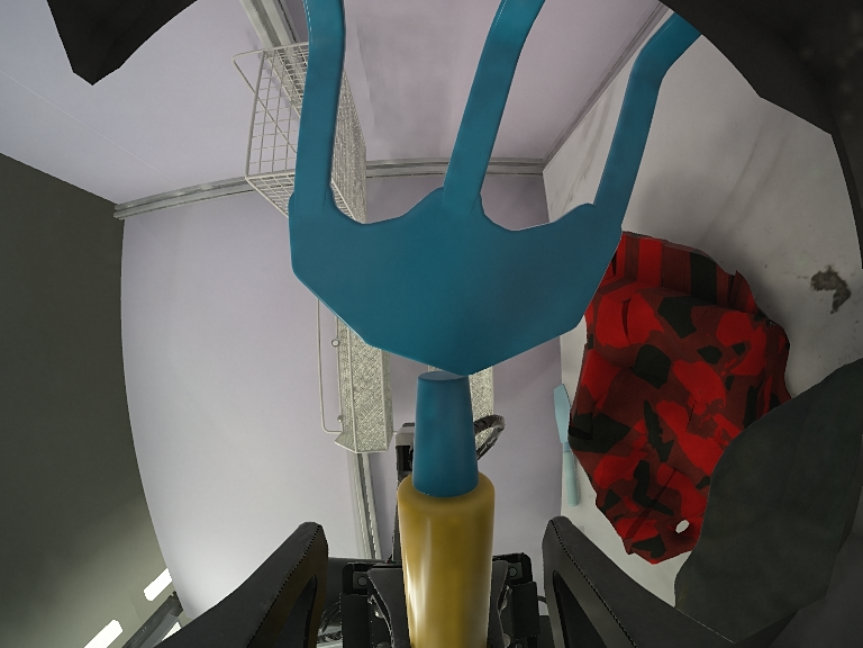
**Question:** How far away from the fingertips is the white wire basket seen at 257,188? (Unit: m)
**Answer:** Looks like 0.335m.

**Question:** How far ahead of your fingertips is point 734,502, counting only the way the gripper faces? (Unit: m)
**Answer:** 0.018m in the pointing direction.

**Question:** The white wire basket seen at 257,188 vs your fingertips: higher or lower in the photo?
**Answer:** The white wire basket seen at 257,188 is higher in the photo.

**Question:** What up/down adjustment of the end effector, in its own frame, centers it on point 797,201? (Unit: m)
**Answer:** In gripper coordinates, the vertical correction needed to align with point 797,201 is 0.102m up.

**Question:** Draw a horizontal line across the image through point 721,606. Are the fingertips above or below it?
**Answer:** The fingertips appear above point 721,606 in the image.

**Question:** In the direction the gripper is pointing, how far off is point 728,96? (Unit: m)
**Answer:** Looks like 0.177m.

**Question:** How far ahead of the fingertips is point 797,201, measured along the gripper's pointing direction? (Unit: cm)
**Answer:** Point 797,201 is 10.8cm ahead.

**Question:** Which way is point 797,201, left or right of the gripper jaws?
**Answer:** I'd say right.

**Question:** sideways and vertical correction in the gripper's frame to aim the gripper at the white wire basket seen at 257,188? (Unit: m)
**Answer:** It's 0.159m left and 0.087m up in the gripper's frame.

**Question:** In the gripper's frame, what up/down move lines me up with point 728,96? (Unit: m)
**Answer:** The gripper's vertical error to point 728,96, expressed in its own frame, is 0.177m up.

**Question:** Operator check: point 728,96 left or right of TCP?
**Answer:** Looks like right.

